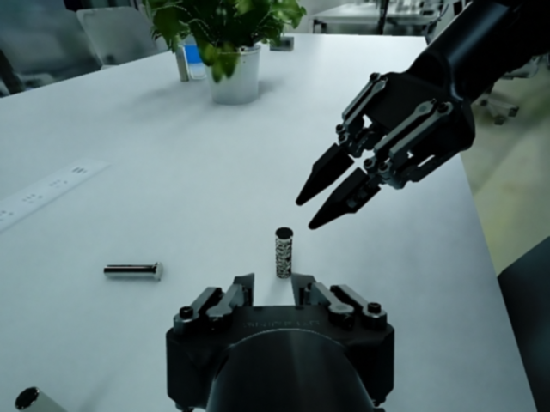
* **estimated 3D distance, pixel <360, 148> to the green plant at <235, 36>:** 56.6 centimetres
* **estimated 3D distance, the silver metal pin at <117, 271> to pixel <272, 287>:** 16.2 centimetres
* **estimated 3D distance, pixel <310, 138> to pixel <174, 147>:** 26.7 centimetres
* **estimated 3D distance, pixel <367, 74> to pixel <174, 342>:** 106.0 centimetres
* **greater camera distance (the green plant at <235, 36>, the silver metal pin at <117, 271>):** The green plant
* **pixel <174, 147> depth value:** 54.9 centimetres
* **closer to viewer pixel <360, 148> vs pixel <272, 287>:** Pixel <360, 148>
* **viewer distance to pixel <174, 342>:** 10.7 centimetres
